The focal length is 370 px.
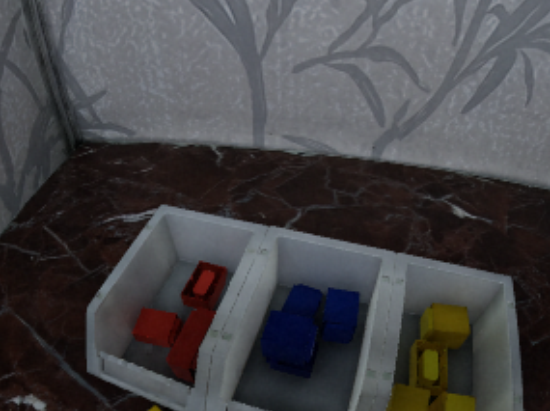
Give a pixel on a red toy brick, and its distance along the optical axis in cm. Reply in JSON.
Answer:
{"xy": [155, 325], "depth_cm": 33.7}

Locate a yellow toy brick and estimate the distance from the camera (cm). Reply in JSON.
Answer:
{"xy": [433, 377], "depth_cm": 28.4}

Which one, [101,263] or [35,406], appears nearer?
[35,406]

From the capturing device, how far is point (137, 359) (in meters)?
0.323

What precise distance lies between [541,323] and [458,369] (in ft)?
0.458

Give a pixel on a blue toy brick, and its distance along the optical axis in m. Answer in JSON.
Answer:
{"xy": [296, 344], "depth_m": 0.289}

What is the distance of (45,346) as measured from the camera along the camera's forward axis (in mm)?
331

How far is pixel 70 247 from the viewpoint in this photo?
44.3 cm

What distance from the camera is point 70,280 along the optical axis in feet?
1.317

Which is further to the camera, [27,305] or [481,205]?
[481,205]

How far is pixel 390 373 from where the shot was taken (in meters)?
0.238

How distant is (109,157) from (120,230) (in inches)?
7.99

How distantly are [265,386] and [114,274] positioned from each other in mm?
170

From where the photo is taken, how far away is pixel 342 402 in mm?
292

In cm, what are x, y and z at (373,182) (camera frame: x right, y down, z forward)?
(14.5, -3.5, 53.6)

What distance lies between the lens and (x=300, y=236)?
343 mm

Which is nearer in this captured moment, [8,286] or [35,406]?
[35,406]

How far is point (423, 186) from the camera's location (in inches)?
20.86

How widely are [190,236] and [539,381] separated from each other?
41.0cm

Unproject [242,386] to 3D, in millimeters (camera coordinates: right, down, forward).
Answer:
(-29, 163, 306)
